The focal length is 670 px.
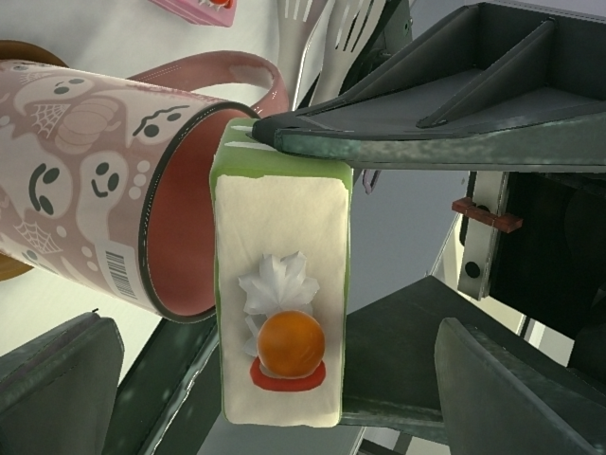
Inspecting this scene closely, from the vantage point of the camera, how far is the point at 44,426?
109 mm

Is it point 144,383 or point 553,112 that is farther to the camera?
point 144,383

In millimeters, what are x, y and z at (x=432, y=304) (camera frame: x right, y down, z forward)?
(40, 24, 207)

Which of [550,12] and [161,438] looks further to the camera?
[161,438]

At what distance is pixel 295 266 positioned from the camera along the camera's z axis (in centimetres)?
13.4

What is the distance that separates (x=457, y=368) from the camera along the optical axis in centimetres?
12.9

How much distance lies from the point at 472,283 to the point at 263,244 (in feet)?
0.343

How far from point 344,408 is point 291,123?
7.0 cm

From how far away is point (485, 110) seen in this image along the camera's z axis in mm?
150

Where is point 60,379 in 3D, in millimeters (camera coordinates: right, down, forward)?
(-42, 26, 115)

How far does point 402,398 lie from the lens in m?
0.167

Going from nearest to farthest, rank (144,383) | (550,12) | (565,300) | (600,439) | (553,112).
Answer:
(600,439) < (553,112) < (550,12) < (565,300) < (144,383)

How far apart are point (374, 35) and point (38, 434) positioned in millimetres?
573

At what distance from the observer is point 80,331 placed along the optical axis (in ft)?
0.425

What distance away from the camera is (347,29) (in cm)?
56.4

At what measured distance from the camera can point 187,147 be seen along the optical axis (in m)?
0.308

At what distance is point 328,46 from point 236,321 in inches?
18.04
